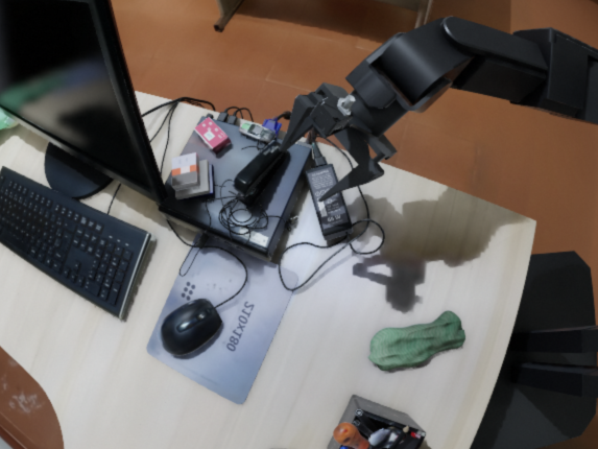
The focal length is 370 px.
How far back from the lens is the spot at pixel (513, 317)?
A. 74.2 cm
B. 109.9 cm
C. 50.1 cm
C.
How far back from the lens is the black monitor at (39, 47)?
A. 35.5 cm
B. 23.3 cm
A.
How far back from the lens is the black mini computer at (228, 159)?
A. 57.1 cm
B. 37.2 cm
A.
